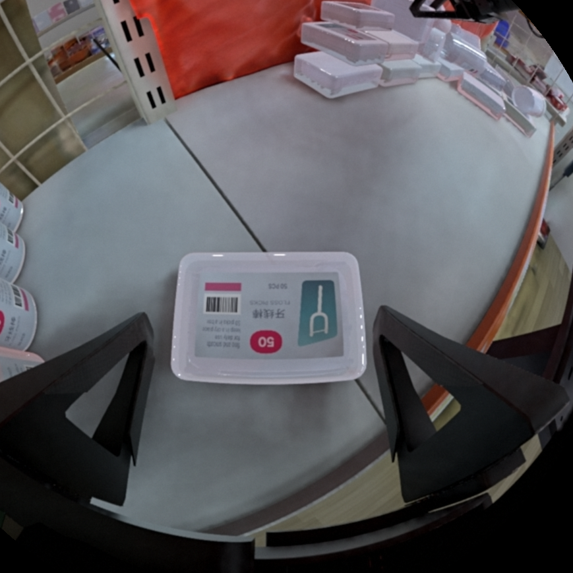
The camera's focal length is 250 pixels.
For the plastic box near (280, 340), the width is 2 inches.
The image puts the wire mesh near (3, 168) at a depth of 6 inches.
In the comparison between the box near (357, 49) and the plastic box near (280, 340), the closer to the camera is the plastic box.
